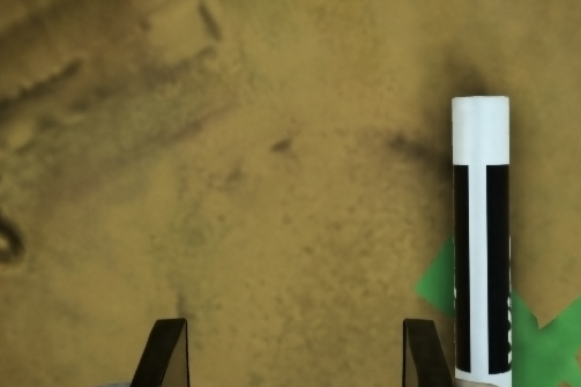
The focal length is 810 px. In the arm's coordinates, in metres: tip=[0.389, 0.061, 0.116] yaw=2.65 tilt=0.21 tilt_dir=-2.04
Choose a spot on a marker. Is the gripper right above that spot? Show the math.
Marker: pixel (477, 311)
Spot straight below the gripper: (302, 294)
Error right in the image ≈ 0.053 m
Error up in the image ≈ -0.002 m
Image right, in the arm's axes = (cos(yaw), sin(yaw)) = (cos(2.65), sin(2.65)) = (-0.882, 0.472)
Image up, in the arm's axes = (-sin(yaw), cos(yaw)) = (-0.472, -0.882)
Move = error right × image right + error up × image up = 0.053 × (-0.882, 0.472) + (-0.002) × (-0.472, -0.882) = (-0.046, 0.027) m
New position = tip + move = (0.389, 0.061) + (-0.046, 0.027) = (0.343, 0.088) m
Distance to move = √((-0.046)² + 0.027²) = 0.053 m
Lined up (within 0.02 m)? 0.053 ≥ 0.02, so no
